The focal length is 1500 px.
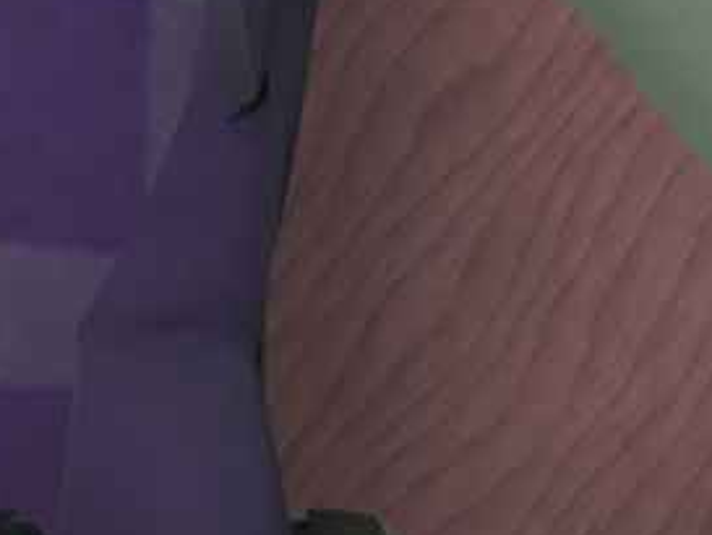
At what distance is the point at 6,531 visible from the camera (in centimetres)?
7.7

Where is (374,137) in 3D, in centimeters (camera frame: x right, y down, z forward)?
(0.2, -1.4, 16.9)

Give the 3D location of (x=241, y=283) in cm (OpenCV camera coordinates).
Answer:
(-0.7, 0.1, 8.8)

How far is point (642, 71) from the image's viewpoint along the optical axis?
9.37 inches

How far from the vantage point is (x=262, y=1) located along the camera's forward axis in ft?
0.284

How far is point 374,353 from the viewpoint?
165 mm

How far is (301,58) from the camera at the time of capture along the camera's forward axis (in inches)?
3.47

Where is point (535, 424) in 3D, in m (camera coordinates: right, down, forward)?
(0.021, 0.018, 0.176)

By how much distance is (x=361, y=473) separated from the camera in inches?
6.38

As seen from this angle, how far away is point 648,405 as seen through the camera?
7.31 inches

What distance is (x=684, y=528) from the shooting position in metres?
0.186

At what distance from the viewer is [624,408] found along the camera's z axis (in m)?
0.183
